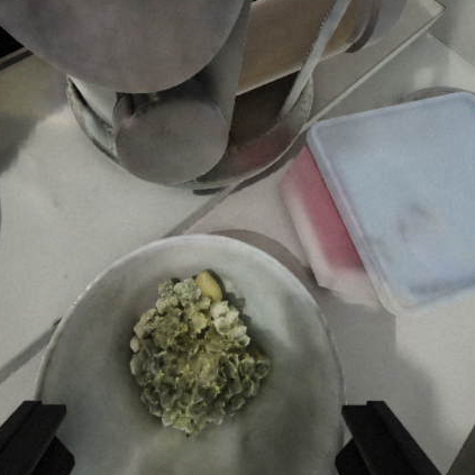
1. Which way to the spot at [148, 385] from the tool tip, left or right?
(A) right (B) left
B
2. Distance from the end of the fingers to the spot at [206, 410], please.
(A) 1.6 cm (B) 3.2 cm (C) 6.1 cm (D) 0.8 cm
C
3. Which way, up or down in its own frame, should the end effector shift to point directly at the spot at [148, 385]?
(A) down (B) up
A
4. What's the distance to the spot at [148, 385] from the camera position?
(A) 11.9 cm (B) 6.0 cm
A
